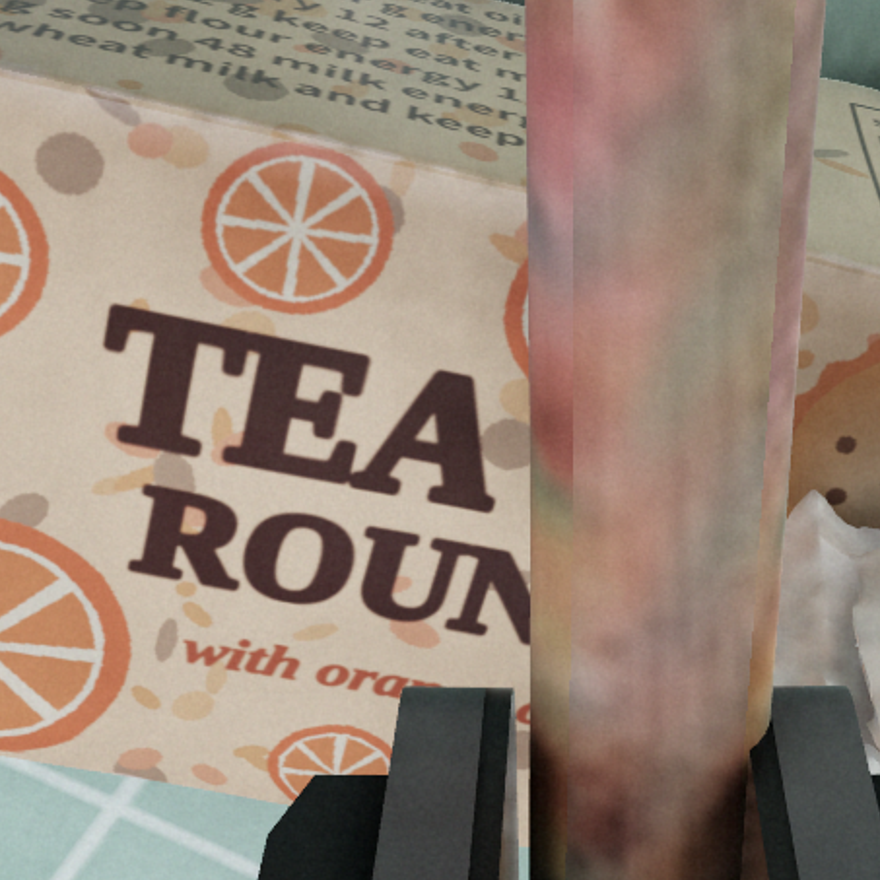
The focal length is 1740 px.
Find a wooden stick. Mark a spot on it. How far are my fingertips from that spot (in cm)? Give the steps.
Where the fingertips would meet: pixel (625, 877), depth ~ 10.6 cm
Wooden stick: pixel (620, 816), depth ~ 9.9 cm
Forward = object depth - fingertip depth = 9.9 - 10.6 = -0.7 cm
Right of the fingertips ~ 0.0 cm
Down from the fingertips ~ -0.5 cm
Straight-line distance = sqrt(forward**2 + right**2 + down**2) = sqrt((-0.7)**2 + 0.0**2 + (-0.5)**2) = 0.9 cm
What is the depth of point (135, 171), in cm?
16.5
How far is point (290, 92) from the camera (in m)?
0.171
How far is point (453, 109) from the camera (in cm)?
17.7
